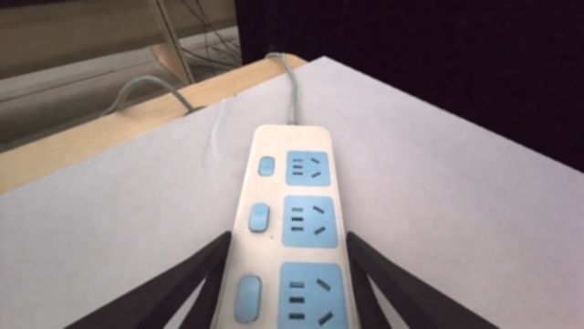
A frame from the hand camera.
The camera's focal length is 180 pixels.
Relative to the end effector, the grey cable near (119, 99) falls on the left.
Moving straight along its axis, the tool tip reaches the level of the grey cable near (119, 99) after 16.6 cm.
